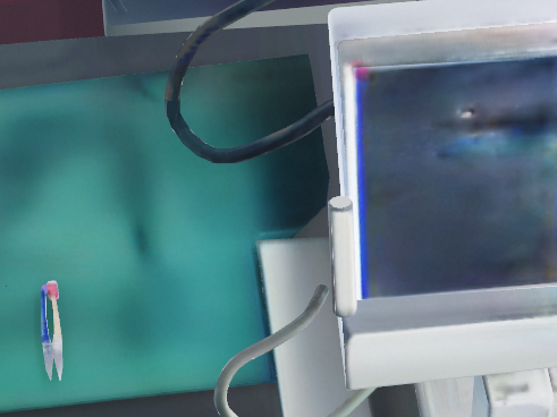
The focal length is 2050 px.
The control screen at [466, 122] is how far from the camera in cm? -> 129 cm
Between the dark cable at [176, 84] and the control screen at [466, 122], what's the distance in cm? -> 62 cm
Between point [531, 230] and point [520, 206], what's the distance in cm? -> 2 cm
